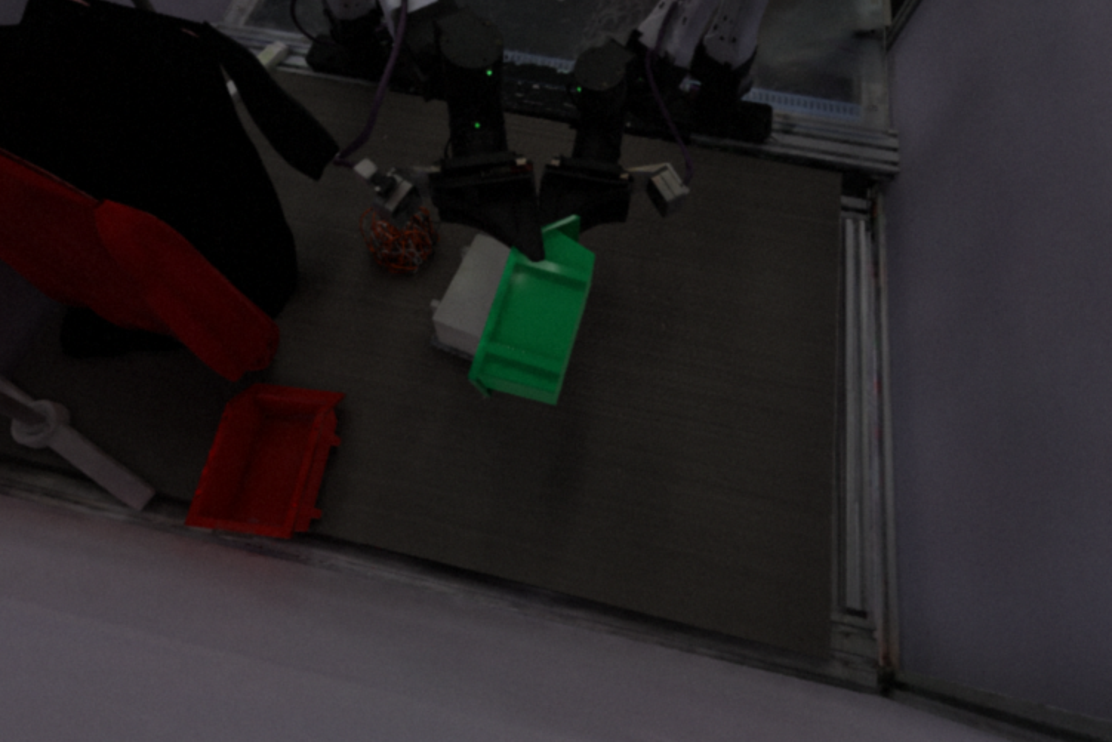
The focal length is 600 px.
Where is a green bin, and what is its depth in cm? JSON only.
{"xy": [524, 345], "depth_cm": 55.2}
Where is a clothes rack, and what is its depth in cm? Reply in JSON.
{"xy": [5, 396], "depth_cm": 69.9}
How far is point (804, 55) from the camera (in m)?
1.085
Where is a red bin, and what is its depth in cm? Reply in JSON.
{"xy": [295, 428], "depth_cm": 78.7}
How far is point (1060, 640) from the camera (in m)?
0.518
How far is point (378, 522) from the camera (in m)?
0.742
